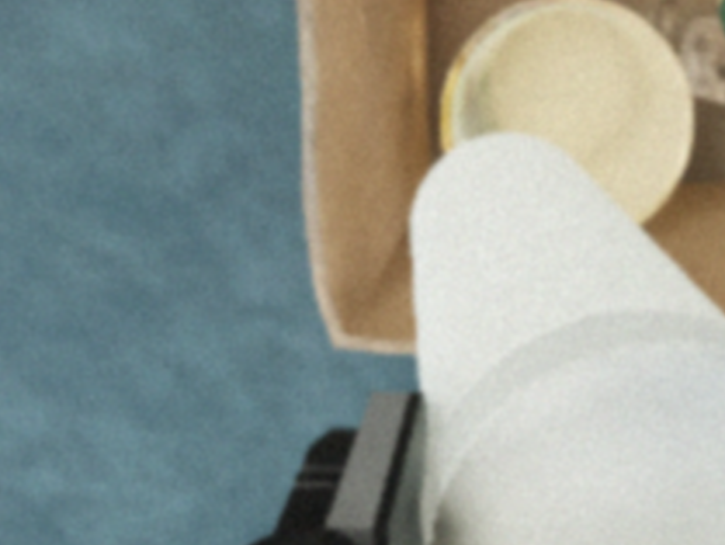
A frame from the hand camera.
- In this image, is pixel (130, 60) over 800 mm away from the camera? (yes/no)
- No
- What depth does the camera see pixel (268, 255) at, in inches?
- About 17.7 in
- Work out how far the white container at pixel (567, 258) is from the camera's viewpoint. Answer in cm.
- About 16.5 cm
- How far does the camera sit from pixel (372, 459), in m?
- About 0.138 m
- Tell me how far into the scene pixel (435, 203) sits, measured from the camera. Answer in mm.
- About 221 mm
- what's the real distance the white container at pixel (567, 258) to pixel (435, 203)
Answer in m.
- About 0.059 m
